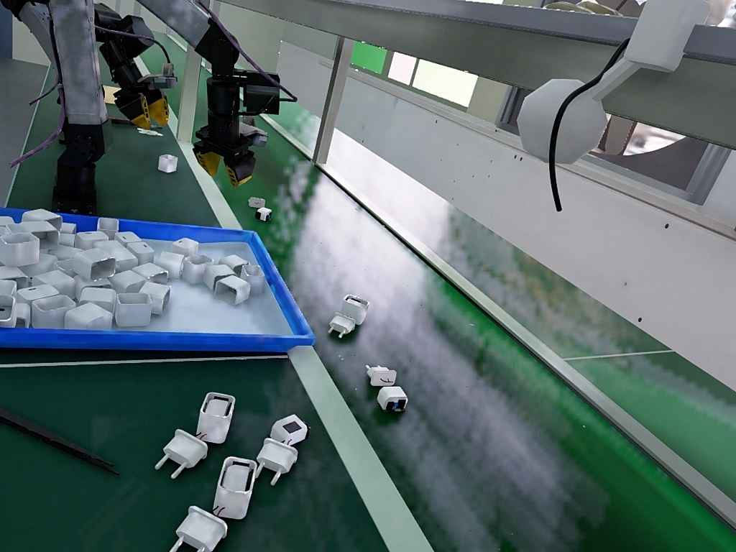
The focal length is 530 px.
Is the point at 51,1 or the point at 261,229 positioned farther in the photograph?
the point at 261,229

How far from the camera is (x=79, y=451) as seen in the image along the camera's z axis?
0.473 m

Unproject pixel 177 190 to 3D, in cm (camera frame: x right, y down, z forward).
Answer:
(-42.1, -19.0, 118.2)

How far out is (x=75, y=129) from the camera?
35.69 inches

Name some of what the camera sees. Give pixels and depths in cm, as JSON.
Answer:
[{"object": "white adapter", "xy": [211, 425], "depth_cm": 52.3}, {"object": "casing", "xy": [139, 313], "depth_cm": 66.3}, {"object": "black tweezers", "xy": [48, 435], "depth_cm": 48.1}]

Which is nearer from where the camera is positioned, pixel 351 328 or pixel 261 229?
pixel 351 328

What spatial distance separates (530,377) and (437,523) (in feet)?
1.246

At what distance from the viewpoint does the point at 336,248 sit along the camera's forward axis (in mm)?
1136

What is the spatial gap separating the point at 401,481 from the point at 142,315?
0.372m

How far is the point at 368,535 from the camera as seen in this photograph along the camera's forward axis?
484 mm

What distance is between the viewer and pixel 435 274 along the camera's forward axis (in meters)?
1.152

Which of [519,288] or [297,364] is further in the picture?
[519,288]

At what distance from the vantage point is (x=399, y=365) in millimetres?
775

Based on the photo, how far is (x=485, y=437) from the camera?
2.210 feet

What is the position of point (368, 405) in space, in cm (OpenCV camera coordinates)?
(0.0, 16.2, 67.0)

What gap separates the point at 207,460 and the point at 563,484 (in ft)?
1.339

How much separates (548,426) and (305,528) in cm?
40.1

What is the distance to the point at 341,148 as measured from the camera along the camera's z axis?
6.988ft
